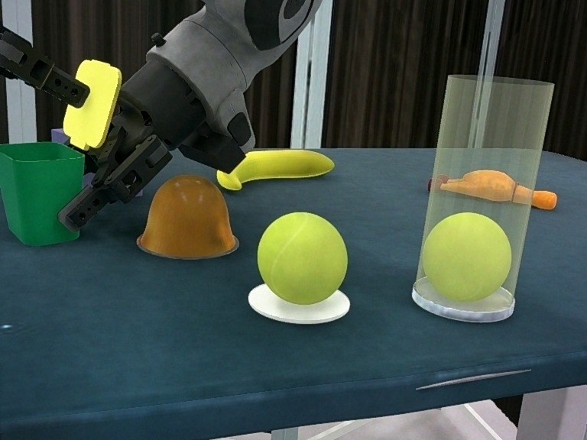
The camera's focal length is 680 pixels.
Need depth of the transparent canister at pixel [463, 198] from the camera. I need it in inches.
18.1
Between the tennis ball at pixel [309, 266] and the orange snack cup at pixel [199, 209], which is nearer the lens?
tennis ball
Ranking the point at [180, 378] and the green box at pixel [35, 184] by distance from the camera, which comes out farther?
green box at pixel [35, 184]
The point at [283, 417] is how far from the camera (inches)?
14.9
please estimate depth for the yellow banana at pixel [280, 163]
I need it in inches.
33.5
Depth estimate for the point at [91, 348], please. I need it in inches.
15.8
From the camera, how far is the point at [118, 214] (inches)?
26.4
